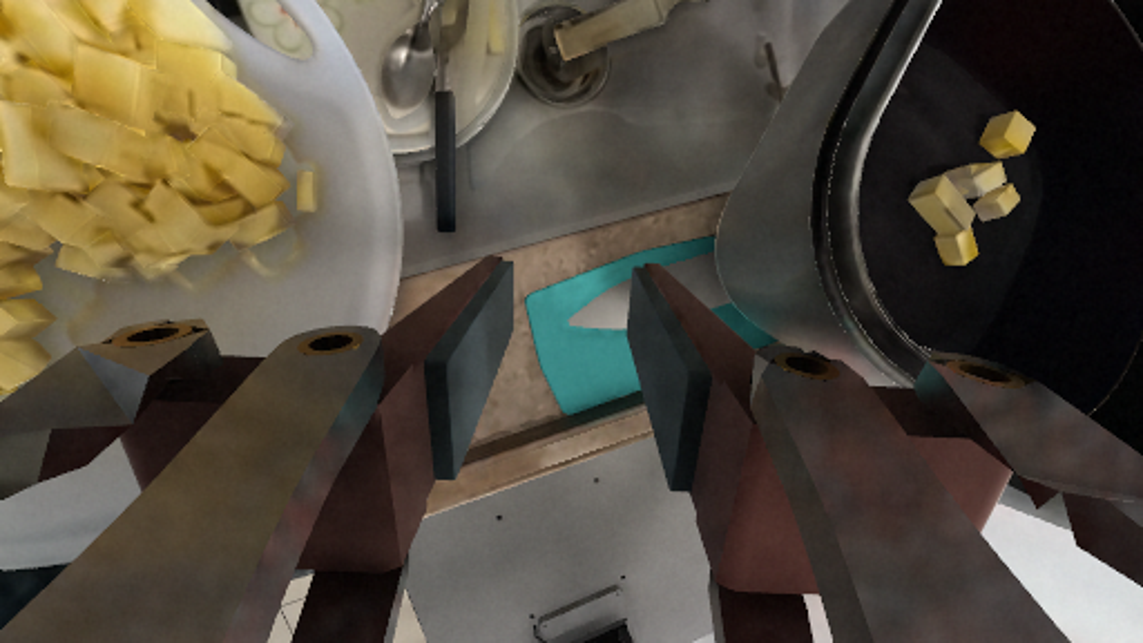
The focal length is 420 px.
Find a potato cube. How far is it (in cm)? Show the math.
Position in the image: (952, 217)
Opposite edges: (920, 180), (964, 231)
Apparent span = √((964 − 920)² + (231 − 180)²) = 67 px
Physical span ≈ 3.8 cm
Distance = focal length × physical span / apparent span = 420 × 3.8 / 67 = 23.8 cm
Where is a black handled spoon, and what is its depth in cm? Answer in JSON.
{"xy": [400, 61], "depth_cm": 31.6}
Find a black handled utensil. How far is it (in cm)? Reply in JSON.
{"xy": [454, 36], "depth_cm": 31.2}
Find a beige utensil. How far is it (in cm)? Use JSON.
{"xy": [646, 14], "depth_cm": 37.1}
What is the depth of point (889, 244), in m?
0.244
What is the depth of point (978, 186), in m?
0.230
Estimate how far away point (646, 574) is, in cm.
83.2
